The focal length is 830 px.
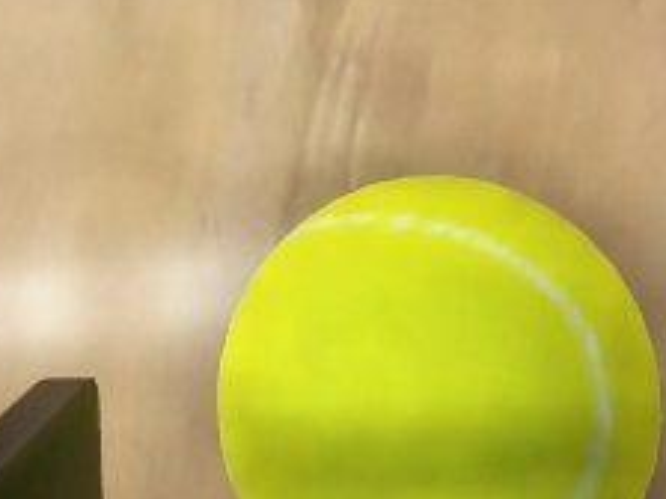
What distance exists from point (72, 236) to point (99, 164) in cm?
1.4

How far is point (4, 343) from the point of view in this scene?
0.16 metres

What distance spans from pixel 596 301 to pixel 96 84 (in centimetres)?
9.6

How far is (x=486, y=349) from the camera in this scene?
0.10 meters

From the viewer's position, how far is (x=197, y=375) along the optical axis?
161 millimetres

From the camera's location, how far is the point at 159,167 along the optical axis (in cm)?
15.3

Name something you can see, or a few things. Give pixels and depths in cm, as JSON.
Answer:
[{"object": "yellow ball", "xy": [495, 426], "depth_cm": 9.5}]

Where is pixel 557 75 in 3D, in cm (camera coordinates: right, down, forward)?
(4.0, -3.1, 14.3)

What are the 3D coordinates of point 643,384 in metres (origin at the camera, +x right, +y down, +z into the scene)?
(0.040, 0.017, 0.106)

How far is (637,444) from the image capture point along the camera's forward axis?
0.10 meters

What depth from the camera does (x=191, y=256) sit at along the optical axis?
0.16 m

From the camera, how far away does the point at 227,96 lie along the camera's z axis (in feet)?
0.49

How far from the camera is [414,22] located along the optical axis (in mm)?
143
